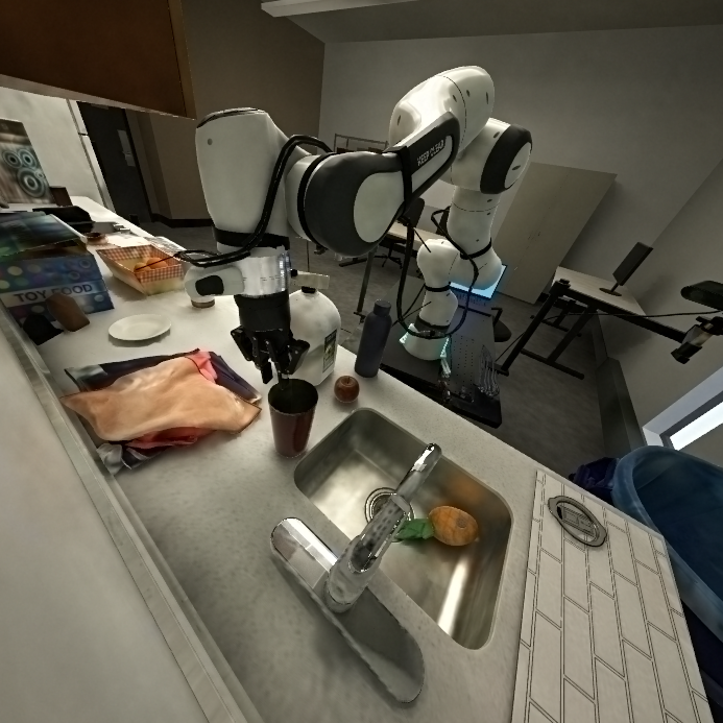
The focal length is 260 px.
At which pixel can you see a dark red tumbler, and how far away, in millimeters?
[299, 411], 524 millimeters

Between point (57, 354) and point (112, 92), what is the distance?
1.942 feet

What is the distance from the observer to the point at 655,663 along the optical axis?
0.386 m

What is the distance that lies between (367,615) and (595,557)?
42.3cm

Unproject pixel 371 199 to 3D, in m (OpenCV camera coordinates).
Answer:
(0.008, -0.163, 0.255)

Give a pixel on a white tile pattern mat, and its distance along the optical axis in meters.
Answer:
[585,660], 0.370 meters

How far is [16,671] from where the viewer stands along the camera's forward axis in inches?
2.72

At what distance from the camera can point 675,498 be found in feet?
2.827

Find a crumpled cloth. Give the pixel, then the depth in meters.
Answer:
(142, 391), 0.454 meters

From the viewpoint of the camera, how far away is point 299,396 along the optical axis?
19.82 inches

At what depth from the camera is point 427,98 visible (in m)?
0.342

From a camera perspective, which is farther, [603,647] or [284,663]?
[603,647]

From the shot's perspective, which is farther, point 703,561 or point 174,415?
point 703,561

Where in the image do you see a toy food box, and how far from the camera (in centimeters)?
(14, 259), 57.1 centimeters

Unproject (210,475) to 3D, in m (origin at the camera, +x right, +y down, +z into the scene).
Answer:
(-0.276, 0.201, 0.448)

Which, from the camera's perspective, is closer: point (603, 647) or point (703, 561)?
point (603, 647)

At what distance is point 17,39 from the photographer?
0.834ft

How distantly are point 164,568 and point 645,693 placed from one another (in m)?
0.649

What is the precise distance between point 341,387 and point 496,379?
70.5cm

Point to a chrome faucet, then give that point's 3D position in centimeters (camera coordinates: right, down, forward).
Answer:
[347,587], at (-1.9, 26.1, 30.2)

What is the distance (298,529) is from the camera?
0.405 metres

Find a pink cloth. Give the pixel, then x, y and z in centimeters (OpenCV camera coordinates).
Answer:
(177, 433), at (-34.8, 13.2, 46.4)

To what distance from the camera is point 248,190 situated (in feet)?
0.826
